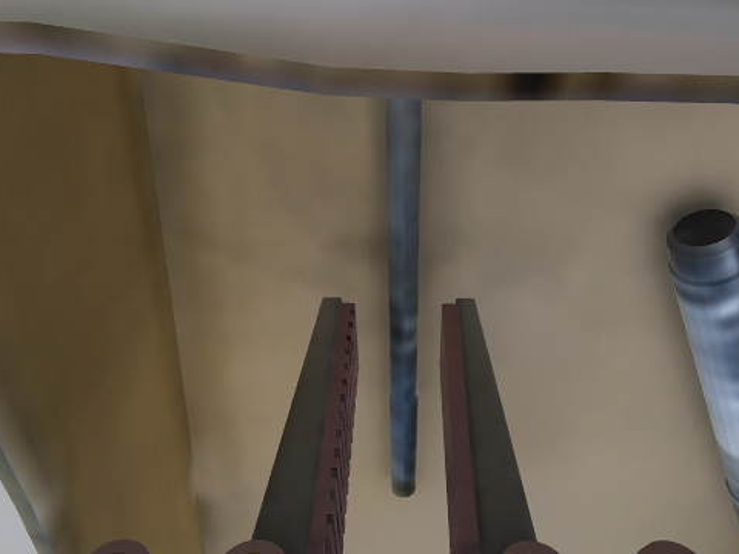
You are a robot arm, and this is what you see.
Okay, how far behind pixel column 59, row 54 does pixel column 422, row 245 sit?

3.7 inches

From the camera's viewpoint, is pixel column 230, row 503 closer in than the thin dark pen seen at column 404, row 457? Write 1 for yes and 0 for no.

0

Ranking pixel column 68, row 287 and pixel column 385, row 180 by distance from the camera, which comes out farther?

Pixel column 385, row 180

If I'm looking through this camera, how far away is pixel column 324, row 300?

5.4 inches

